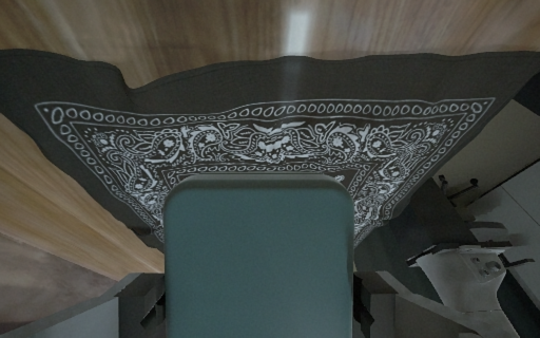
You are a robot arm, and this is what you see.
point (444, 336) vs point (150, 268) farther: point (150, 268)
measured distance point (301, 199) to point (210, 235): 0.036 m
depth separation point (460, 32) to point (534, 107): 0.196 m
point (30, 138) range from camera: 0.214 m
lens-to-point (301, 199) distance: 0.074 m
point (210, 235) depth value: 0.074 m
